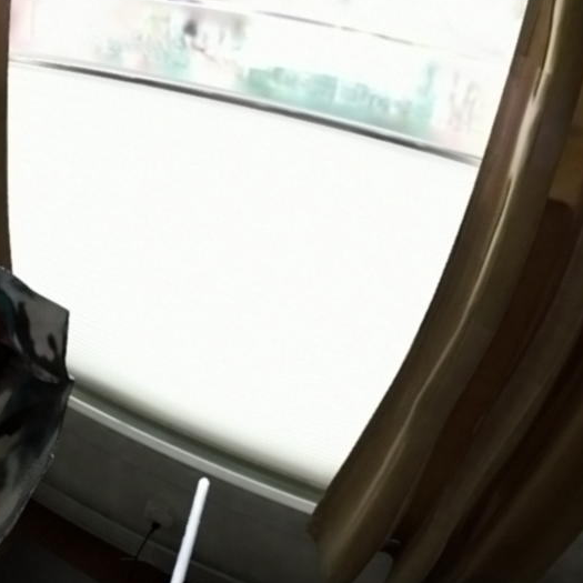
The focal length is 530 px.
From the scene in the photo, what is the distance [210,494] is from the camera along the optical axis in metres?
1.36

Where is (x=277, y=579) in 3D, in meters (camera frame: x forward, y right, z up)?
(1.611, -0.008, -0.968)

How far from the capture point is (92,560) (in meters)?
1.69

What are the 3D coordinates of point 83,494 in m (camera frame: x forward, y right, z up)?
(1.713, -0.706, -0.758)

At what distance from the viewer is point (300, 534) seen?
1336 mm

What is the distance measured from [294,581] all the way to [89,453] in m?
0.80

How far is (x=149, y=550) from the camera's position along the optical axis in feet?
5.58

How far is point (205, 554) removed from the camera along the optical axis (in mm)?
1655

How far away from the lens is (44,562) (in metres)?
1.22

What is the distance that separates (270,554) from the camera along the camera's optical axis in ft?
5.09

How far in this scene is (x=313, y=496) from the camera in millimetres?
1275

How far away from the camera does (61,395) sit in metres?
0.18

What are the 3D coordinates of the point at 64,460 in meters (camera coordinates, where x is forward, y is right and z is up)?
(1.648, -0.747, -0.608)
